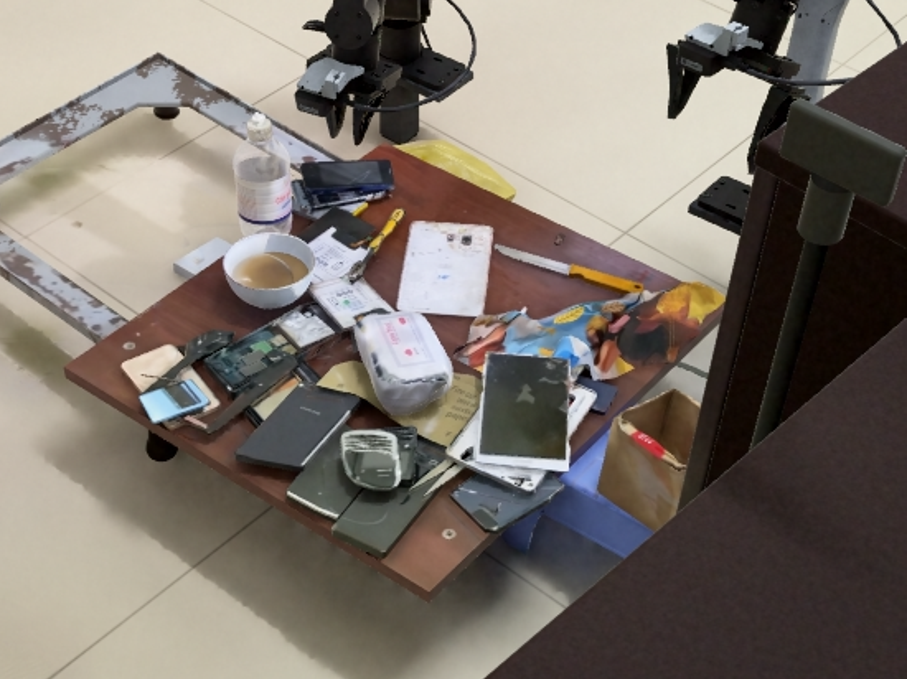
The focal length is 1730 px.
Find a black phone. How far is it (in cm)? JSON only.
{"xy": [368, 175], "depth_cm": 226.1}
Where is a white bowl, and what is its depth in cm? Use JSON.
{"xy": [266, 257], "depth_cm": 212.6}
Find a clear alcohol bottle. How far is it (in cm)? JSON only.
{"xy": [271, 193], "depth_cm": 212.7}
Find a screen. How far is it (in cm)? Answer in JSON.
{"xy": [513, 432], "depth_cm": 190.4}
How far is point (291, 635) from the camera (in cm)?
192.2
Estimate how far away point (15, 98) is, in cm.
263.9
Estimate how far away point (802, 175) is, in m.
1.312
